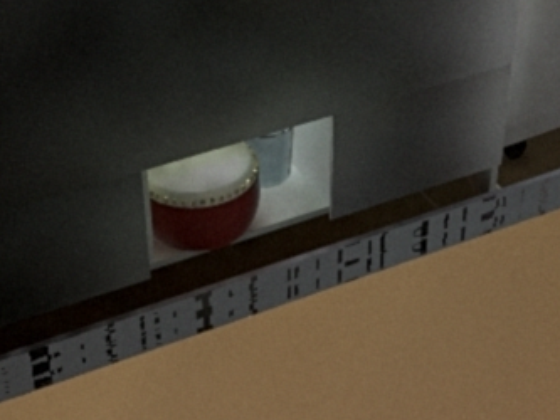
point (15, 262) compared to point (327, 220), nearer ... point (15, 262)
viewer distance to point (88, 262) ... 1.8 metres
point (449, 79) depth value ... 1.9 metres
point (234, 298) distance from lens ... 1.9 metres
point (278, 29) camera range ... 1.7 metres
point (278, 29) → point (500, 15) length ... 0.4 metres
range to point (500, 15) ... 1.9 metres
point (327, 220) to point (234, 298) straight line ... 0.3 metres
